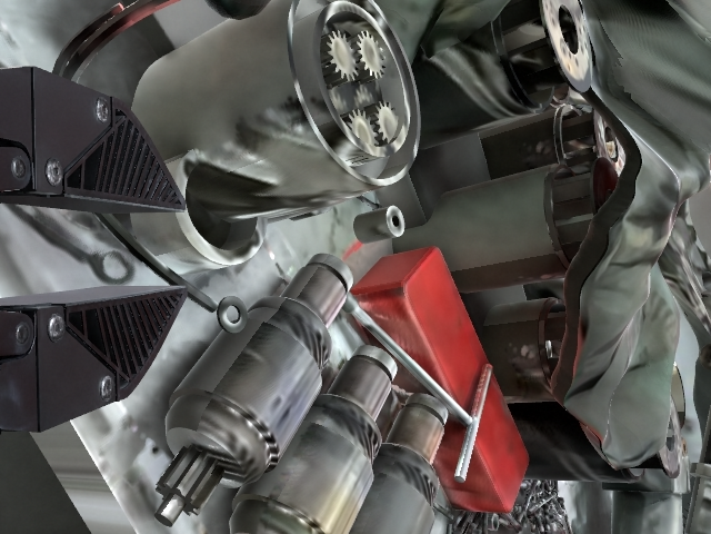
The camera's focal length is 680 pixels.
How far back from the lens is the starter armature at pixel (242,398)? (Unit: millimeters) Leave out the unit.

290

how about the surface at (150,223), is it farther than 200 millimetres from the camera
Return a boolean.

True

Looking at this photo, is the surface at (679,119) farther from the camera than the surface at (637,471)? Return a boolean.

False

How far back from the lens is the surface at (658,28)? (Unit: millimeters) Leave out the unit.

436

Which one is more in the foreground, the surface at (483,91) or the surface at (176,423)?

surface at (176,423)

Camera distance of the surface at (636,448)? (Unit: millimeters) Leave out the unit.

452

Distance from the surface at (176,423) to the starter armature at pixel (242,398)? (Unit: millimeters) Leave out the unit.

31

